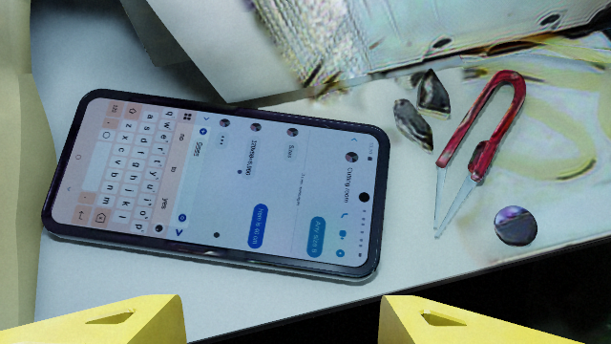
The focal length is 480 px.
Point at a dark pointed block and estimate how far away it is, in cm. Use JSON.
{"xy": [413, 131], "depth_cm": 25.0}
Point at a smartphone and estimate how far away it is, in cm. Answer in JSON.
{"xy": [325, 183], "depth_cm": 23.6}
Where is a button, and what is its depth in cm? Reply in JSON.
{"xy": [514, 231], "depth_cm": 23.6}
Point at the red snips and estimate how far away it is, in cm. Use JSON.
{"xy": [476, 160], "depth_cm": 24.4}
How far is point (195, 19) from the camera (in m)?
0.182
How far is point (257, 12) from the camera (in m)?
0.188
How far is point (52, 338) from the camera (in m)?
0.060
